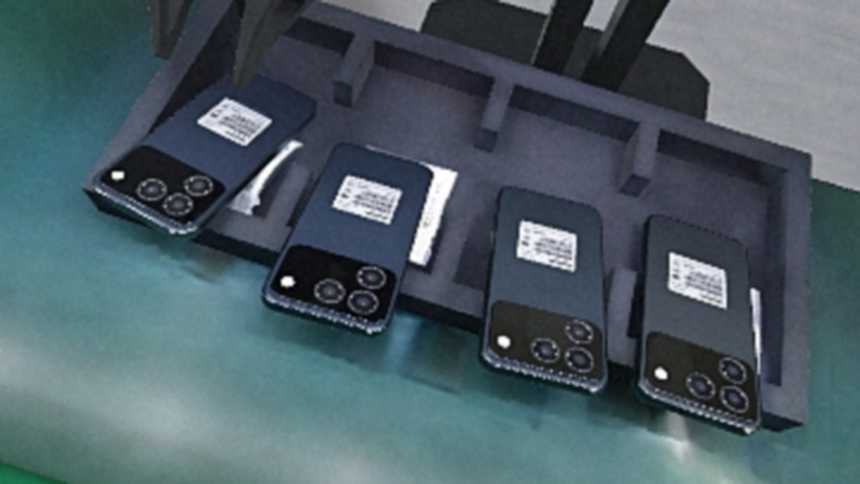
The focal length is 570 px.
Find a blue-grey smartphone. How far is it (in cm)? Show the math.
Location: (334, 242)
Edges: (295, 222), (409, 255)
Apparent size = √((409 - 295)² + (255 - 222)²) = 119 px
True size ≈ 7.6 cm
Distance from the camera = focal length × true size / apparent size = 570 × 7.6 / 119 = 36.4 cm
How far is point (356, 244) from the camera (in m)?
0.363
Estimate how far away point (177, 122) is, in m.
0.398
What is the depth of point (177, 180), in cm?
36.8
